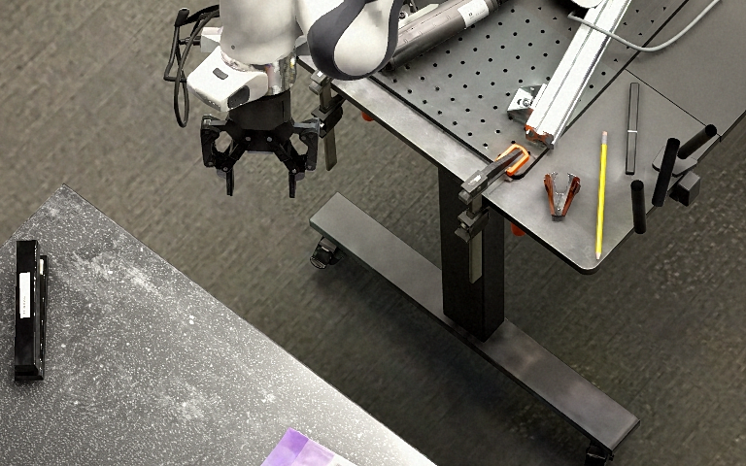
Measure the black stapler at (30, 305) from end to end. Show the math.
Actual size ≈ 17.2 cm
Edge pixels: (29, 380), (32, 239)
Apparent size = sqrt((32 - 29)^2 + (380 - 239)^2) = 141 px
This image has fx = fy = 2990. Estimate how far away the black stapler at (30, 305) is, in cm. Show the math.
Depth = focal length * actual size / apparent size = 2990 * 17.2 / 141 = 364.7 cm
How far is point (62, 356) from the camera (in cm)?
362.4
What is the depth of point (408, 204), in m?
4.68
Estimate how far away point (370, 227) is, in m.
4.57
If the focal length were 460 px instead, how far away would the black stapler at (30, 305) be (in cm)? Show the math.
Depth = focal length * actual size / apparent size = 460 * 17.2 / 141 = 56.1 cm
